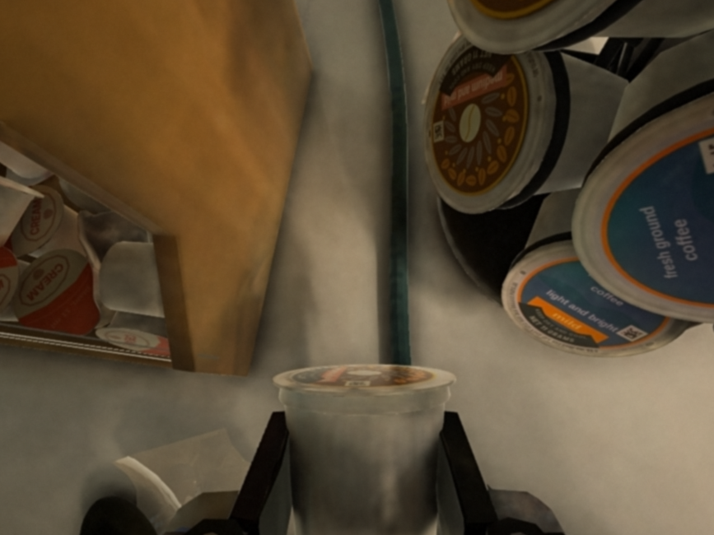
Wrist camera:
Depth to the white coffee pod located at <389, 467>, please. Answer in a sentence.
The white coffee pod located at <389, 467> sits about 88 millimeters away.
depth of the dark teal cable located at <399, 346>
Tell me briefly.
169 millimeters.
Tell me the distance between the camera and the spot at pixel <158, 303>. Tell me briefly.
137 millimeters.
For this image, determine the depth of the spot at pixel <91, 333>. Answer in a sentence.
The depth is 184 millimeters.
